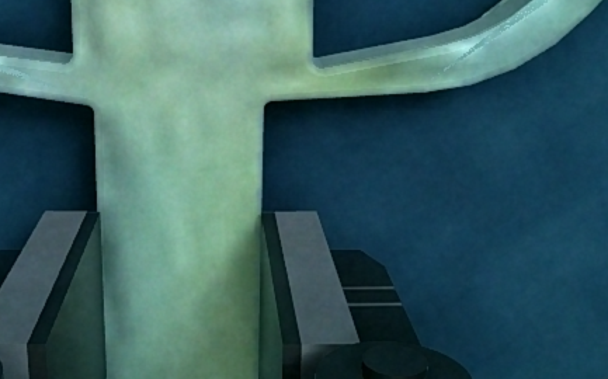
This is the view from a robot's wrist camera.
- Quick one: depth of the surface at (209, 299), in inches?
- approximately 4.5 in
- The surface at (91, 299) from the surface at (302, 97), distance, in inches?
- approximately 1.3 in
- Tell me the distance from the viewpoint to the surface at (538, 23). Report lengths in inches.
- approximately 4.2 in
